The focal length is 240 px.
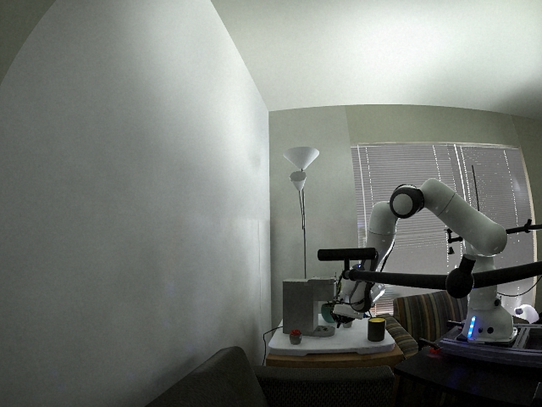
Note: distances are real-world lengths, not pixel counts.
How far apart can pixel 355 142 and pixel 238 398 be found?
2074 mm

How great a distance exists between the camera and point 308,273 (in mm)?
1920

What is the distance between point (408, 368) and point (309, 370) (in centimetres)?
40.4

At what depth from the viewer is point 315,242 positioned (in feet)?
6.42

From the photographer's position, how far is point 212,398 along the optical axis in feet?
1.50

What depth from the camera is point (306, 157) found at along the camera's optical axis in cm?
170.4

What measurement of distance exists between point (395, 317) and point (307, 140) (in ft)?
5.41

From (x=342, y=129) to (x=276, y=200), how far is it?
91.2 centimetres

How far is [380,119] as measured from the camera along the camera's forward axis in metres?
2.02

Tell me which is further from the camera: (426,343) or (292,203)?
(292,203)

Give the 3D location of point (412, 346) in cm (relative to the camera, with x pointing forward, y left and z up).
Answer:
(85.3, -67.4, -68.2)

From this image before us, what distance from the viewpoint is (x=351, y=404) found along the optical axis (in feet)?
2.13

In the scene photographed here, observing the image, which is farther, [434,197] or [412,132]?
[412,132]

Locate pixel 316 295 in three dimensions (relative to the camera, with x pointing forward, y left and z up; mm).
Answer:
(1092, -222, -451)

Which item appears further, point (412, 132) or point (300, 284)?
point (412, 132)

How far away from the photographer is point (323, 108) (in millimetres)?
2160

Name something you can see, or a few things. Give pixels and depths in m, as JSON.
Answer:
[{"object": "floor lamp", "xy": [305, 158], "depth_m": 1.705}, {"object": "grey coffee maker", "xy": [299, 298], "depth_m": 1.124}, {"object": "dark candle", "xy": [374, 330], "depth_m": 0.903}]

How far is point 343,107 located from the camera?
6.957ft
